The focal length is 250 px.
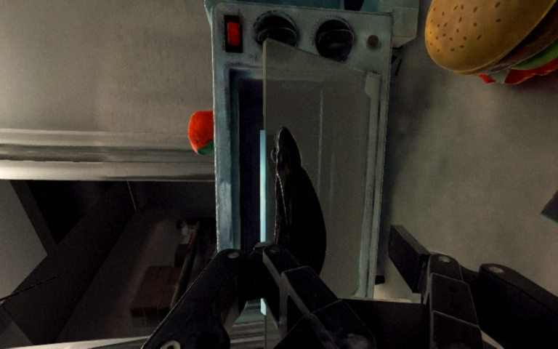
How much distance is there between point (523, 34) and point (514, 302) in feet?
0.387

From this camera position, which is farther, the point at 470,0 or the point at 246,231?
the point at 246,231

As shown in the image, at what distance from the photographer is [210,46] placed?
102.9 cm

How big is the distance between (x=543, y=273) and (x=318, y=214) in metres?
0.137

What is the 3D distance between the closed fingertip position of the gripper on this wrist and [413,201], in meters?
0.140

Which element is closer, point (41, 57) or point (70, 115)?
point (41, 57)

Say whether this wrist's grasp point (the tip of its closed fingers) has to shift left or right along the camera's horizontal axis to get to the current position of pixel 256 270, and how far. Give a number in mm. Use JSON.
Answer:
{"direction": "left", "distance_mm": 49}

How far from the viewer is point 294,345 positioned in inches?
2.79

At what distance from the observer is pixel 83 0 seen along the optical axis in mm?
908

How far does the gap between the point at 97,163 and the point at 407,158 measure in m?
1.363

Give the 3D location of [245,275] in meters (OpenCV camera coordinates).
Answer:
(-0.015, 0.044, 0.108)

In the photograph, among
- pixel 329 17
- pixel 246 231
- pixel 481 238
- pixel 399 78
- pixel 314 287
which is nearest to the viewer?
pixel 314 287

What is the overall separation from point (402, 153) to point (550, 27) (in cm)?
17.0

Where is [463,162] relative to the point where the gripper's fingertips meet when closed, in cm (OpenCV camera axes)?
(10.9, -4.8, 3.4)

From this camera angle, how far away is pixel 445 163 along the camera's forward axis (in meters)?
0.217

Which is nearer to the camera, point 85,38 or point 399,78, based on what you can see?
point 399,78

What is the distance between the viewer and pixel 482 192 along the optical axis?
18.3cm

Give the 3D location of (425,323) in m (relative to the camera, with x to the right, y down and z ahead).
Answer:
(0.047, 0.048, 0.079)

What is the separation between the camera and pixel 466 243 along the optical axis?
0.198 m

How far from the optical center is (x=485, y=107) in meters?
0.180

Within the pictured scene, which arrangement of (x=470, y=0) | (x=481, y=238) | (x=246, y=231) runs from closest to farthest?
(x=470, y=0), (x=481, y=238), (x=246, y=231)

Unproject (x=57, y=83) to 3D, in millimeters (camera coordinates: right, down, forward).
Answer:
(-916, -376, 1025)

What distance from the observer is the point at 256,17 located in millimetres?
224

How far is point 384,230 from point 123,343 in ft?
6.210

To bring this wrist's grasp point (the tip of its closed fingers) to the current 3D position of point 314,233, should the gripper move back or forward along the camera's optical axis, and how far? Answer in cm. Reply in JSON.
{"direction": "back", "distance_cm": 1.9}

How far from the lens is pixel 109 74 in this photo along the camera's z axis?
3.397 ft

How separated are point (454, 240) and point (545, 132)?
0.337 feet
